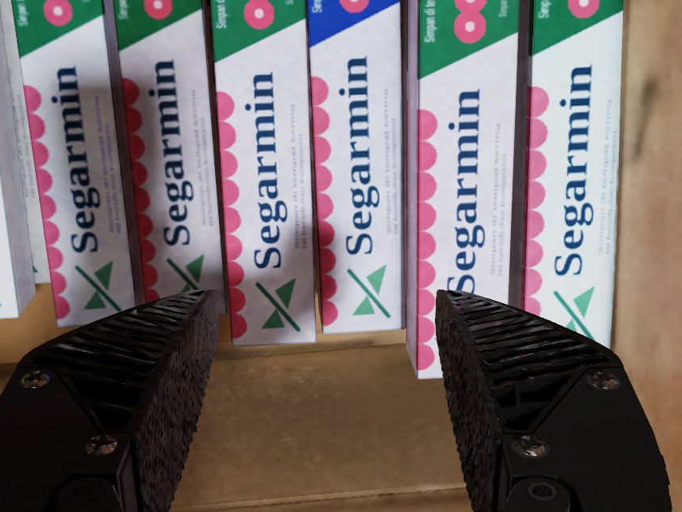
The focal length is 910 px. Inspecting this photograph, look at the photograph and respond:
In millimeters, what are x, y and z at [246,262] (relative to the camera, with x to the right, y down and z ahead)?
(-46, 3, 445)

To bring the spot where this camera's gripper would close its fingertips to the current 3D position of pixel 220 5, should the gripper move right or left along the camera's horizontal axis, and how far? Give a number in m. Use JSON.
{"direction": "left", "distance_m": 0.051}

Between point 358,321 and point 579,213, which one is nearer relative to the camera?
point 579,213

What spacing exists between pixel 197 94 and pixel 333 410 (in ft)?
0.669

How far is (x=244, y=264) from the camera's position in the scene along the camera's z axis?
445mm

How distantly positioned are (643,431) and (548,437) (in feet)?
0.050

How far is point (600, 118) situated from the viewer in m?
0.399

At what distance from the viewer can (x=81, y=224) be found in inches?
18.54

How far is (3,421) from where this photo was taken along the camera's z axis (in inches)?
5.70

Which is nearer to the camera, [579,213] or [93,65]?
[579,213]

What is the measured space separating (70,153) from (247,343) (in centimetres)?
13.1

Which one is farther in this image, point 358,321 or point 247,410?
point 247,410

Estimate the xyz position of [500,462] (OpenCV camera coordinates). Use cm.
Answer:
(2.5, 3.2, 14.2)

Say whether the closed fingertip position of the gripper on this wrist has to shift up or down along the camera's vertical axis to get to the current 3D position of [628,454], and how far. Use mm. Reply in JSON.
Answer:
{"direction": "down", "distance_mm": 19}

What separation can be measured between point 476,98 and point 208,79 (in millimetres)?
142

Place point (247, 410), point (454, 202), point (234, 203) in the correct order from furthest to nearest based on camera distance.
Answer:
1. point (247, 410)
2. point (234, 203)
3. point (454, 202)

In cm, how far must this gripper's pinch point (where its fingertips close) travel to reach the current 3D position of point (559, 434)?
8.2

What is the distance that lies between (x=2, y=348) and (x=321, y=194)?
0.296m

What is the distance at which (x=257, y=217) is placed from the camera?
439 mm

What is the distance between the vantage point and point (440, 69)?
387mm

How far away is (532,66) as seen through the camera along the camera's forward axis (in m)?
0.390

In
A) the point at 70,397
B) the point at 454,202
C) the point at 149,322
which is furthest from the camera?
the point at 454,202

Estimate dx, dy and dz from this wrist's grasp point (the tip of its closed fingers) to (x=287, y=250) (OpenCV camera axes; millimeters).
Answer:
(-23, -13, 234)

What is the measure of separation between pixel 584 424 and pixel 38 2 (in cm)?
37.7

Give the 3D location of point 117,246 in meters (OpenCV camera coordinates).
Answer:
(-0.117, -0.005, 0.476)

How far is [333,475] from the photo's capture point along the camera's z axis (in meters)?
0.467

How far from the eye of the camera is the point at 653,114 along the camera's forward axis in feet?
1.202
